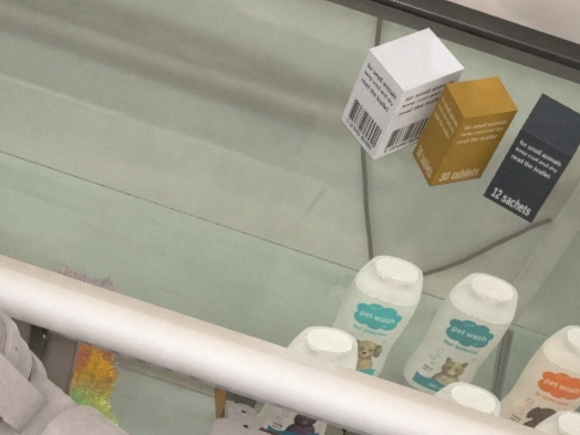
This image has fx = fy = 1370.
Depth of the spot at pixel (558, 62) from the viewer (metres)? No need to be exact.
1.6 m
what depth is the dark carton @ (539, 156) at
Give it in metres. No need to be exact.
1.3 m
Depth of the ochre carton @ (476, 126) from the viewer (metres)? No need to be exact.
1.3 m
i need the depth for the white carton @ (389, 89)
Give it in metres. No need to be exact.
1.3 m
